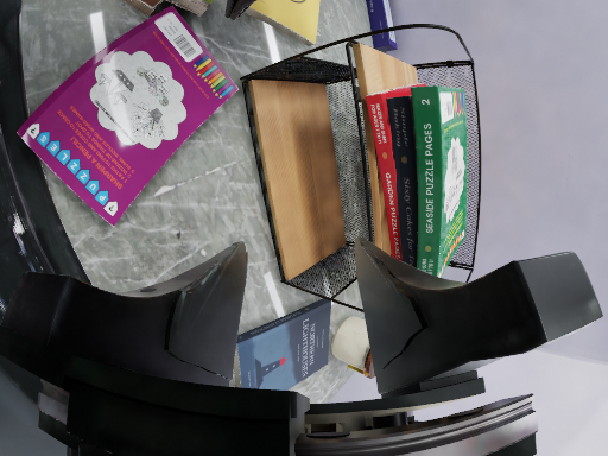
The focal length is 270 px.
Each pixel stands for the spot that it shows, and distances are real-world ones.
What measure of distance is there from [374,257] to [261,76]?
0.295 m

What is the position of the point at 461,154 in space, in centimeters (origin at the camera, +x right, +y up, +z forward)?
(17.8, 8.3, 26.4)

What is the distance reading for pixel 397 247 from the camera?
0.893 feet

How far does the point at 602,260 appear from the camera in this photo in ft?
1.212

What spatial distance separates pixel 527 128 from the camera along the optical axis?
426 millimetres

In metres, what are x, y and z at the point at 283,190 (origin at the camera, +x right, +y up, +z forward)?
(-0.028, 0.051, 0.366)

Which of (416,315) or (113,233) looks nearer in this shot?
(416,315)

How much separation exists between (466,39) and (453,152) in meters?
0.447

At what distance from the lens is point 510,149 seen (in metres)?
0.477

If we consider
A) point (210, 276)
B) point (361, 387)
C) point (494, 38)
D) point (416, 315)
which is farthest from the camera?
point (361, 387)

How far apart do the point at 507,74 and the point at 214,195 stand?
626 millimetres

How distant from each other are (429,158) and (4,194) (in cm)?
37.2

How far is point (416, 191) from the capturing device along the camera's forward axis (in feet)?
0.743

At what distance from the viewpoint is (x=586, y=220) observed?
386 mm

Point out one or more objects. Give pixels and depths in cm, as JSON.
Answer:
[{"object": "white jar", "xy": [347, 350], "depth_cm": 51.1}, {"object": "wire mesh shelf", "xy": [301, 175], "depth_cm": 38.7}, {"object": "thick red book", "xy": [374, 105], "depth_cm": 20.7}, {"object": "green book", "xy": [441, 107], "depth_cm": 18.0}, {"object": "purple book", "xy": [108, 111], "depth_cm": 18.2}]

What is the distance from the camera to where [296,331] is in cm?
42.4

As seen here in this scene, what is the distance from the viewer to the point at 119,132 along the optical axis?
19.3 cm

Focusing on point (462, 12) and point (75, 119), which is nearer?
point (75, 119)
